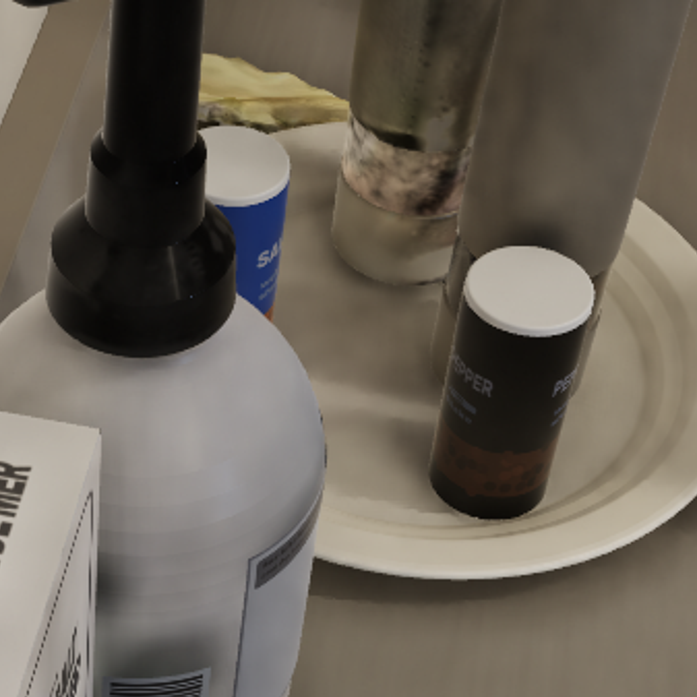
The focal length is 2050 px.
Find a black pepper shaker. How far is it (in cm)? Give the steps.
Location: (497, 412)
Opposite edges: (473, 516), (540, 248)
Span in pixels = √((540 - 473)² + (516 - 248)²) = 276 px
Physical span ≈ 9.3 cm
Distance from the camera = focal length · physical span / span in pixels = 2050 · 9.3 / 276 = 69.1 cm
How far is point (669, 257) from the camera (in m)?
0.748
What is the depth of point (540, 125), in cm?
61.9
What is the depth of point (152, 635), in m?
0.540
